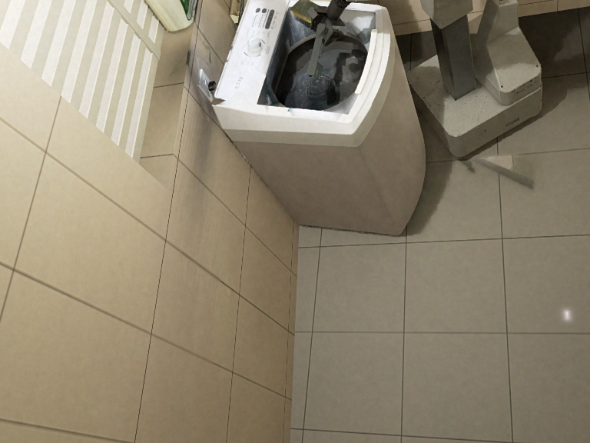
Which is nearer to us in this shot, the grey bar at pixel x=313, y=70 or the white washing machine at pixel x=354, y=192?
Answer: the grey bar
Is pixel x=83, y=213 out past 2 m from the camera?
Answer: no
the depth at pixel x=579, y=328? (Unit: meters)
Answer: 2.42 m
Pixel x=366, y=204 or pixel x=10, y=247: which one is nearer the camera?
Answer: pixel x=10, y=247
